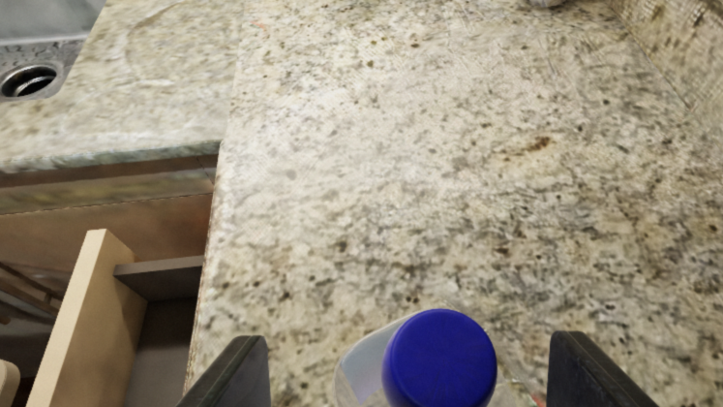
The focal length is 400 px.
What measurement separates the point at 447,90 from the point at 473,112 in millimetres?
43

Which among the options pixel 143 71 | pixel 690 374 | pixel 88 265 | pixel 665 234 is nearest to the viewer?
pixel 690 374

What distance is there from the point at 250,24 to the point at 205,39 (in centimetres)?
5.8

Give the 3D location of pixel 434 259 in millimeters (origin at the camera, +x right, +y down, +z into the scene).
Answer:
(60, 45, 316)

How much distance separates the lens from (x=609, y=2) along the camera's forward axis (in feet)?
1.672

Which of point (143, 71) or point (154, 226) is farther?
point (154, 226)

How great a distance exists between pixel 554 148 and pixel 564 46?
0.171 metres

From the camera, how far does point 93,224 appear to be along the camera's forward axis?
553mm

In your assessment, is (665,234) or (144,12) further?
(144,12)

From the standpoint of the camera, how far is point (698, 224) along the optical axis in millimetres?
313

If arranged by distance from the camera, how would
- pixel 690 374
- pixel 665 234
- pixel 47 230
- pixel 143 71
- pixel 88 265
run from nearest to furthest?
pixel 690 374 < pixel 665 234 < pixel 88 265 < pixel 143 71 < pixel 47 230

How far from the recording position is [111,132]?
17.14 inches

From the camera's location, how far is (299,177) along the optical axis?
0.379 m

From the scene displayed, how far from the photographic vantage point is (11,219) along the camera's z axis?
0.534m

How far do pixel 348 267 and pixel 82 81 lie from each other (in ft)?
1.301

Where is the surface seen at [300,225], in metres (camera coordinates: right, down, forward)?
(-0.051, 0.019, 0.347)

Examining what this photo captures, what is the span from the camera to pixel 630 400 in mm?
57

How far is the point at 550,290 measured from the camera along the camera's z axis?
0.291 metres

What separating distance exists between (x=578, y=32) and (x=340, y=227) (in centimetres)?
39.2

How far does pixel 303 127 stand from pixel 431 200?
0.513 feet

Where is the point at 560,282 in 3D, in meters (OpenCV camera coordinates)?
(0.155, 0.061, 0.294)

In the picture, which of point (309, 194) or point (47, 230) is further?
point (47, 230)

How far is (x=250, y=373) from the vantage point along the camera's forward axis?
0.079 metres
